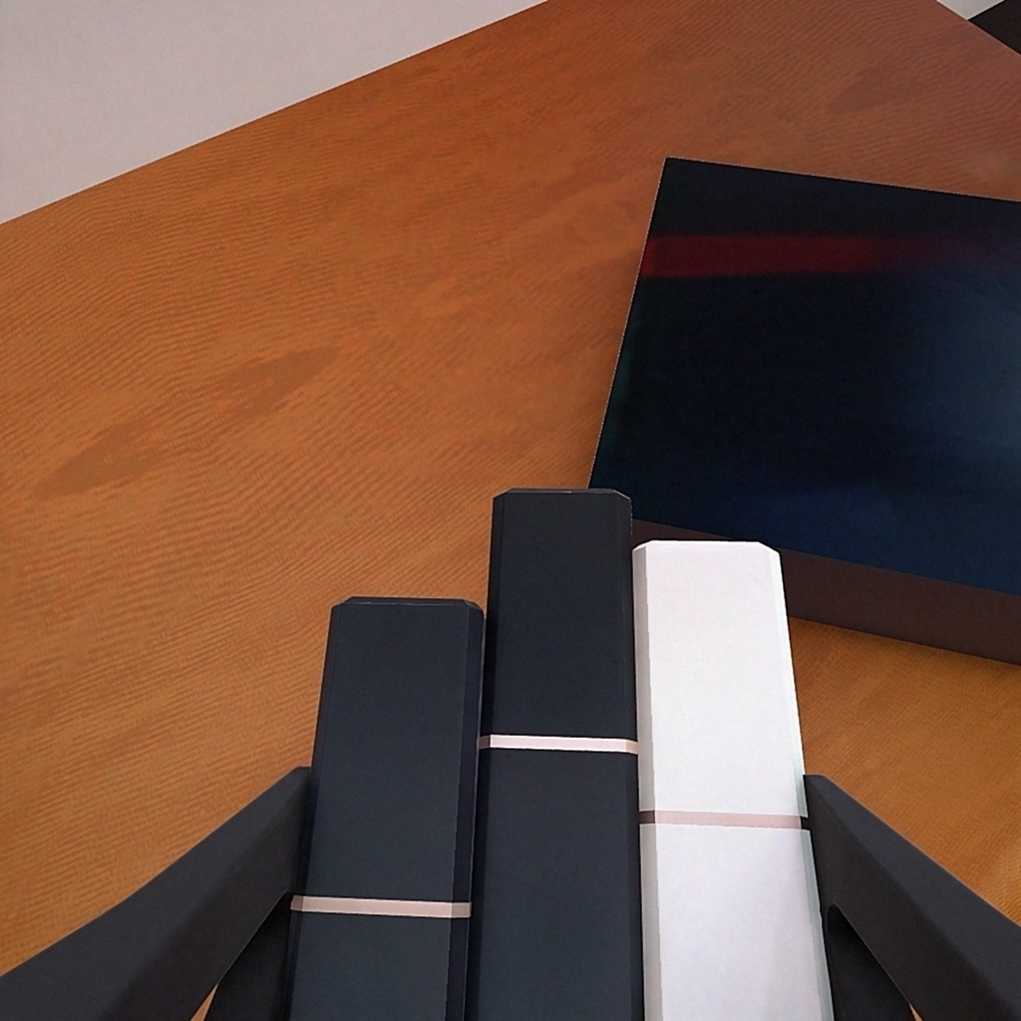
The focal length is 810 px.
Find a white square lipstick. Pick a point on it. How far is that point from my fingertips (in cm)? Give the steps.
Where the fingertips would meet: at (555, 807), depth ≈ 10.5 cm
White square lipstick: at (721, 669), depth ≈ 10.5 cm
Forward = object depth - fingertip depth = 10.5 - 10.5 = 0.0 cm
Right of the fingertips ≈ 2.1 cm
Down from the fingertips ≈ -1.8 cm
Total distance = √(forward² + right² + down²) = √(0.0² + 2.1² + (-1.8)²) = 2.8 cm
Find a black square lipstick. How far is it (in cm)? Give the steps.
Position in the image: (399, 770)
Opposite edges: (306, 805), (475, 816)
Size in pixels = √((475 - 306)² + (816 - 805)²) = 169 px
Physical size ≈ 2.0 cm
Depth = focal length · physical size / size in pixels = 810 · 2.0 / 169 = 9.6 cm
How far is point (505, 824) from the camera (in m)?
0.10
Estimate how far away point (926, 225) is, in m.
0.22
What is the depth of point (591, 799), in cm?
9.9
